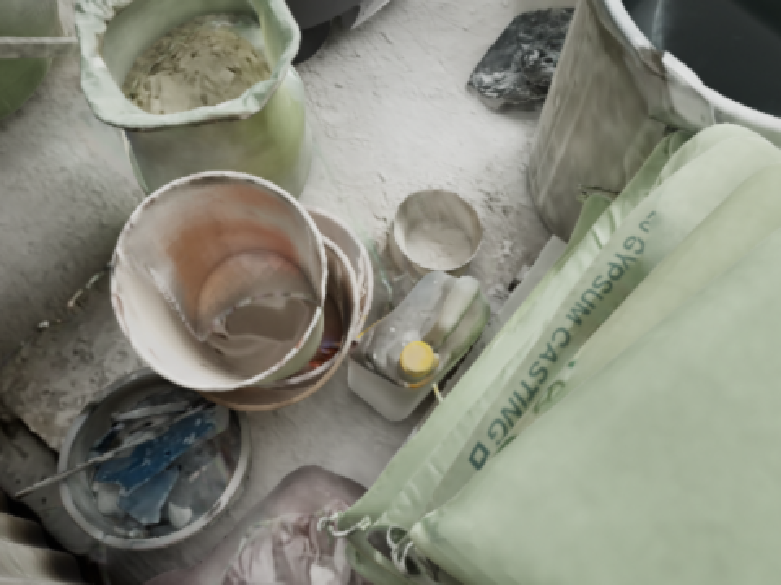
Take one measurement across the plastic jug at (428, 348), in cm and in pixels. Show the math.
Actual size ≈ 11.8 cm
Edge pixels: (390, 313), (451, 368)
Size in the image = sqrt((451 - 390)^2 + (368 - 313)^2) = 82 px
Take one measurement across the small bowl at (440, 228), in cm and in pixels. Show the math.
Actual size ≈ 15.7 cm
Edge pixels: (393, 233), (483, 233)
Size in the image = 483 - 393 = 90 px
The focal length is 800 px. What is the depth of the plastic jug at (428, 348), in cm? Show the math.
Depth = focal length * actual size / size in the image = 800 * 11.8 / 82 = 115.1 cm
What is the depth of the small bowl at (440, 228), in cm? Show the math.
Depth = focal length * actual size / size in the image = 800 * 15.7 / 90 = 139.6 cm
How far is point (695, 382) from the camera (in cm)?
64.7
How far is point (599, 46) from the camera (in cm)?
104.3
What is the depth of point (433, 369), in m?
1.112
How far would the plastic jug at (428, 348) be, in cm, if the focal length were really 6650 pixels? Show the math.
Depth = focal length * actual size / size in the image = 6650 * 11.8 / 82 = 957.0 cm
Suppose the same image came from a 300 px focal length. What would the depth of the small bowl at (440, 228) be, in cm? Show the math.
Depth = focal length * actual size / size in the image = 300 * 15.7 / 90 = 52.3 cm
